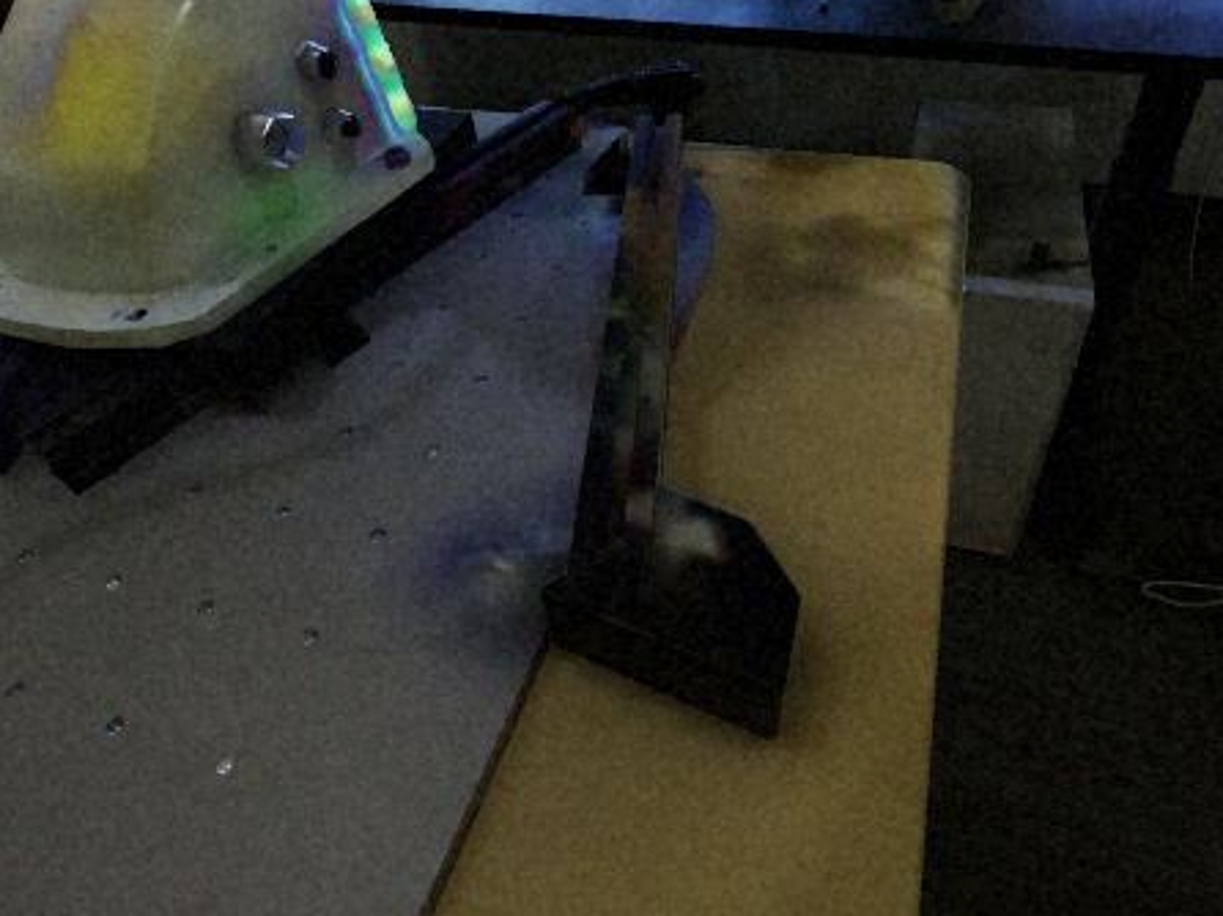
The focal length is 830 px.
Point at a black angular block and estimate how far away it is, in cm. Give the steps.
Position in the image: (739, 629)
Opposite edges: (647, 688), (726, 513)
Span in pixels = √((726 - 647)² + (688 - 513)²) = 192 px
Actual span ≈ 5.6 cm
Distance from the camera = focal length · actual span / span in pixels = 830 · 5.6 / 192 = 24.2 cm
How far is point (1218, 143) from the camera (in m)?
1.47
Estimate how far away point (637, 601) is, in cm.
23.4
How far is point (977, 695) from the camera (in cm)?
99.2
